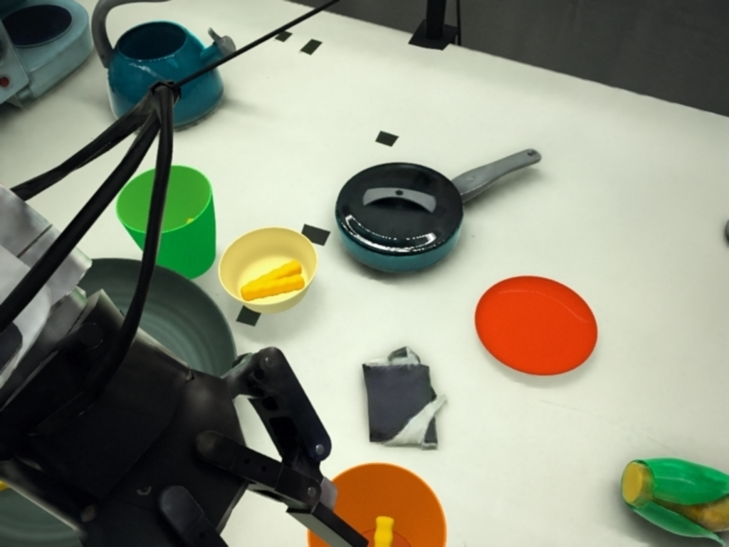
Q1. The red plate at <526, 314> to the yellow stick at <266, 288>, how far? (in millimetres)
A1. 215 millimeters

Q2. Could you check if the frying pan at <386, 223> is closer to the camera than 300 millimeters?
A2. No

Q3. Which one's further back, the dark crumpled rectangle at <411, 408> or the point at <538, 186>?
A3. The point at <538, 186>

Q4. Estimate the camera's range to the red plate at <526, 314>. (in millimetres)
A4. 553 millimeters

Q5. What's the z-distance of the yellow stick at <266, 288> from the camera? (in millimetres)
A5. 555 millimeters

